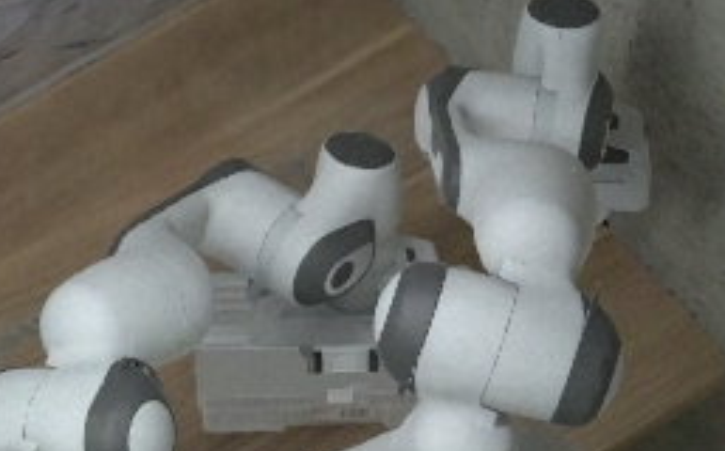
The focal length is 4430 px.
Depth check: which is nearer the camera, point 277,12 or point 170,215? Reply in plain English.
Point 170,215 is nearer.

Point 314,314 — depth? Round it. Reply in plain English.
It's roughly 4.4 m from the lens.

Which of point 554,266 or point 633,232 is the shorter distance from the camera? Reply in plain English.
Looks like point 554,266.

